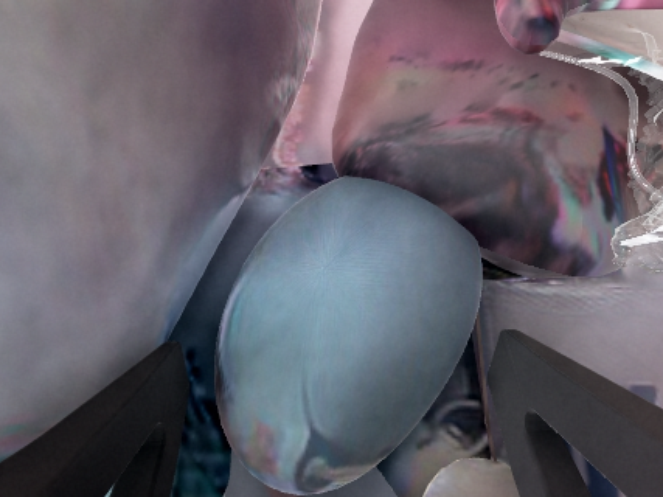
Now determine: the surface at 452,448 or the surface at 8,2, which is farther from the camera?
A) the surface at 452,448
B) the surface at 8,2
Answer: A
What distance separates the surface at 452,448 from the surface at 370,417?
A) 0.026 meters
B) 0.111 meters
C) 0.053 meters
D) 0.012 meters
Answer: A
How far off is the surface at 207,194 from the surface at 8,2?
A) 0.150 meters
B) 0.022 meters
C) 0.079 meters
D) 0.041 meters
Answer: D
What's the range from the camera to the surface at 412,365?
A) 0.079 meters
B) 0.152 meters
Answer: A
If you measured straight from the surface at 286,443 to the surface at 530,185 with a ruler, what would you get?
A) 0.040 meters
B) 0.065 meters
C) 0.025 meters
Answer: B
